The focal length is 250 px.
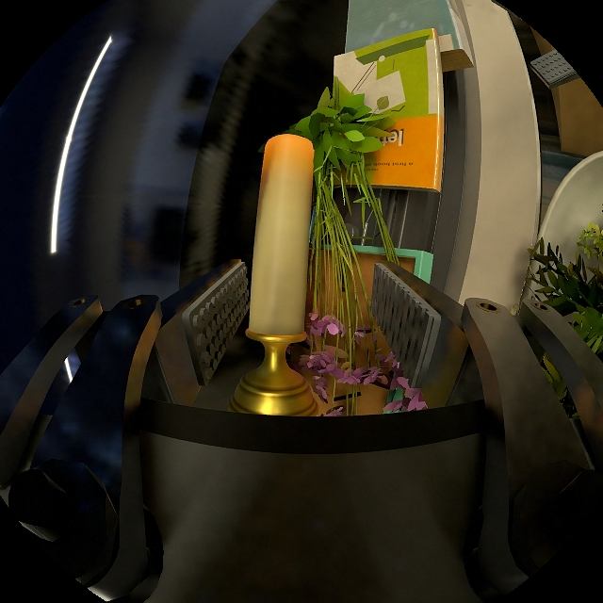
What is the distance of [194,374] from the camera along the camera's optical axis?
0.057 meters

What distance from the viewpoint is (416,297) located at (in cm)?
6.1

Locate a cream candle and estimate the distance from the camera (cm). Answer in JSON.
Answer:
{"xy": [293, 157], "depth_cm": 15.8}

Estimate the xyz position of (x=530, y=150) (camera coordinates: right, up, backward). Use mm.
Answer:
(246, 162, -145)

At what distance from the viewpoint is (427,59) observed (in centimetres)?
10.4

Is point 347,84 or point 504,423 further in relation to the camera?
point 347,84

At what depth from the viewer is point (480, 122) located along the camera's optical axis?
18.1cm

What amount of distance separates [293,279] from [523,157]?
0.921ft

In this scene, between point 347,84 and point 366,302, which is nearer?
point 366,302

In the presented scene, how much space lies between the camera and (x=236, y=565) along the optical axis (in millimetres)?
10

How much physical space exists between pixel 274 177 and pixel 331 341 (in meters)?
0.138

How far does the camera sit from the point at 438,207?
0.200 m

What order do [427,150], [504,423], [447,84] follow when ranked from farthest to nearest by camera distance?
[447,84] > [427,150] > [504,423]

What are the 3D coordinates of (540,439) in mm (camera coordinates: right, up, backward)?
(22, -12, -12)

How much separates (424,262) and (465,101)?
206mm

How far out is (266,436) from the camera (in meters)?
0.022

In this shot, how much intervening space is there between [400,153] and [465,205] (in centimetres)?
9.7

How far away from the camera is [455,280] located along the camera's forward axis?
215mm

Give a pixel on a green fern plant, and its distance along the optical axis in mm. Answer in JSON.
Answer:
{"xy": [558, 304], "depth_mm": 127}
